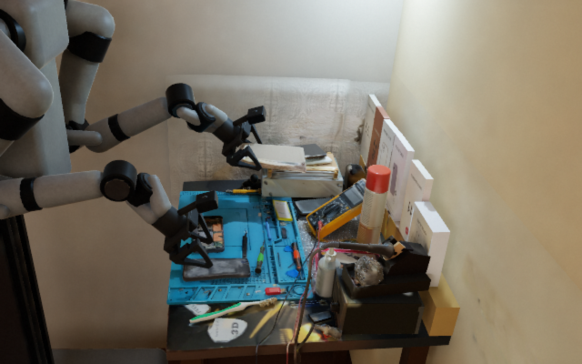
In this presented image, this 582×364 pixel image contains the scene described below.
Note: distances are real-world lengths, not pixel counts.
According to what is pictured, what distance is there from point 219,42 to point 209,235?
0.560m

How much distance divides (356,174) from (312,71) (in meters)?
0.314

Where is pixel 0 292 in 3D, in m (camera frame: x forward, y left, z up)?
(1.190, 0.665, -0.253)

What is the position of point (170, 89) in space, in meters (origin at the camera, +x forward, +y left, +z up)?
(1.188, 0.275, 0.211)

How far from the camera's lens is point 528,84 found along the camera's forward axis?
2.522 ft

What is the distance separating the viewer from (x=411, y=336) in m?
1.014

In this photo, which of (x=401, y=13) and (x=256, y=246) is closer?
(x=256, y=246)

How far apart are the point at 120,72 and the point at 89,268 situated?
68.9cm

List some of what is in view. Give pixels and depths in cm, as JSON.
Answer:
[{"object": "charger box", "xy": [422, 214], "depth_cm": 102.8}, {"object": "soldering iron stand", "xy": [415, 278], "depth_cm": 99.4}, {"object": "blue silicone mat", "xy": [239, 218], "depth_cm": 134.3}, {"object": "black soldering station", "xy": [356, 319], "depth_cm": 97.3}, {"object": "yellow multimeter", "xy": [335, 210], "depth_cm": 129.2}]

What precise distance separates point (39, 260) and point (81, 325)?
297 mm

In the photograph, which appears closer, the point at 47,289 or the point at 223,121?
the point at 223,121

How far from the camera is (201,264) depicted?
1.066 m

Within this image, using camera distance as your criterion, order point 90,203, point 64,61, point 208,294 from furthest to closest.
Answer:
point 90,203 → point 64,61 → point 208,294

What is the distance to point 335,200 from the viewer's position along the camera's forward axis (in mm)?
1326

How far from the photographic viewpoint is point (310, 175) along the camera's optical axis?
4.711ft

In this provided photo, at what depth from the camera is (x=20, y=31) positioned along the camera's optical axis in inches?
34.44

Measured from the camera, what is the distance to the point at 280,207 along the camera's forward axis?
1.380 m

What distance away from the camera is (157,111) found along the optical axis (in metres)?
1.187
